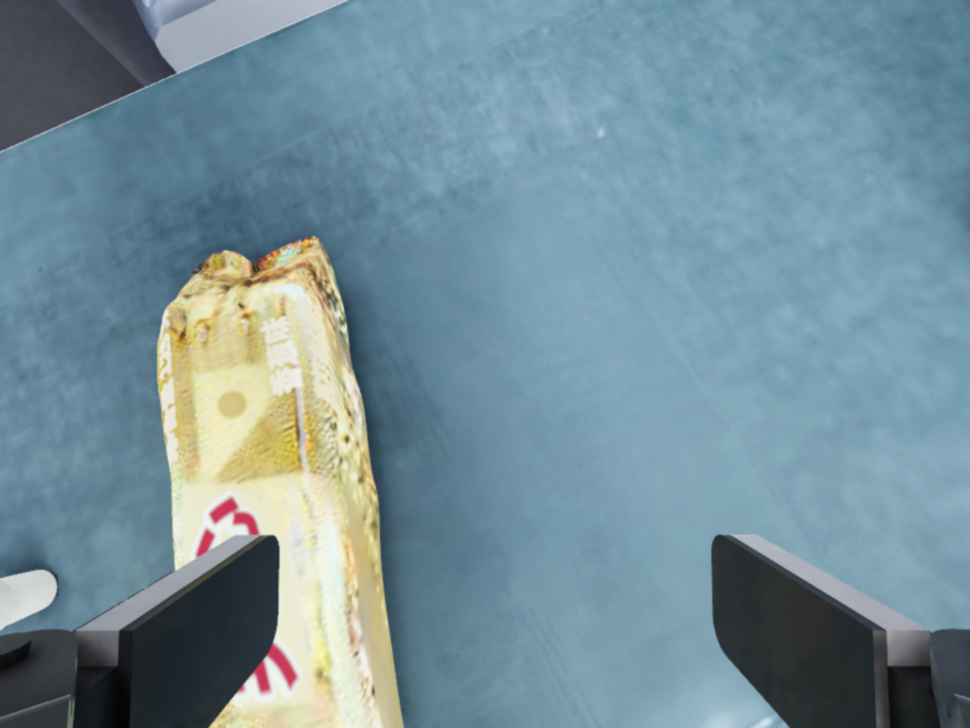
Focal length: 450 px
Fingertips: closer than 0.085 m to pixel <272, 259>?
=> No
Quick check: fingertips to pixel <843, 443>, along the approach axis, how far (m)? Reply in plain English.
=> Pixel <843, 443> is 0.096 m ahead.
how far forward along the tool axis is pixel <638, 577> relative to the finger tips
Measure in m. Reply in plain English.
=> Close to 0.093 m.
Camera frame question: should the TCP go up or down to point at pixel <638, 577>? Reply in plain English.
=> Looks like down.
Which horizontal and vertical shift centers the end effector on pixel <843, 443> (m)? Reply in plain English.
=> Needs 0.150 m right and 0.015 m up to point at pixel <843, 443>.
